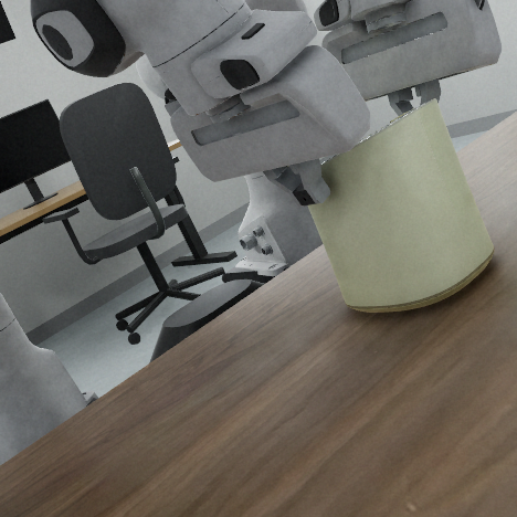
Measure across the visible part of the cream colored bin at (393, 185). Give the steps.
Actual size ≈ 15.1 cm
Edges: (366, 137), (428, 299)
Apparent size = √((428 - 366)² + (299 - 137)²) = 173 px
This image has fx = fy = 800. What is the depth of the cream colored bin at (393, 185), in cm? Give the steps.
Depth = focal length × actual size / apparent size = 800 × 15.1 / 173 = 69.8 cm
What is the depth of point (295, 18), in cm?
58.3
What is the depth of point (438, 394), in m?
0.56
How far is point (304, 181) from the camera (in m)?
0.67
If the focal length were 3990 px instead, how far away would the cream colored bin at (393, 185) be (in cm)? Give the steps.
Depth = focal length × actual size / apparent size = 3990 × 15.1 / 173 = 348.3 cm
